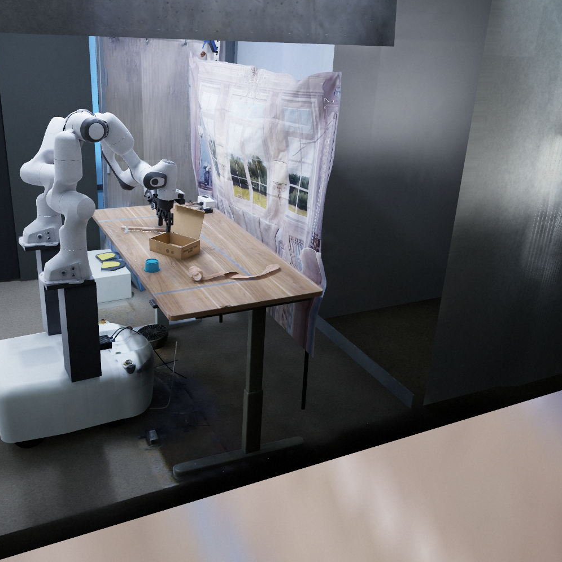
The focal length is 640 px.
> Who is nearer to the camera, pixel (18, 133) or the cardboard box at (181, 244)?
A) pixel (18, 133) B) the cardboard box at (181, 244)
B
> Judging from the image, how far is the tan arm wrap at (198, 277) from the cardboard box at (181, 244)?
A) 44 centimeters B) 28 centimeters C) 103 centimeters D) 67 centimeters
A
> How much distance separates the camera from the tan arm wrap at (198, 277)?
A) 295 centimeters B) 642 centimeters C) 135 centimeters D) 62 centimeters
A
> Is the gap between the camera and pixel (293, 154) smaller than 100 centimeters?
A) No B) Yes
A
> Pixel (354, 118) vs pixel (160, 291): is the first one nearer the camera?
A) No B) Yes
A
> Judging from the image, how far is pixel (382, 87) from pixel (358, 156)?
A) 80 centimeters B) 45 centimeters
B
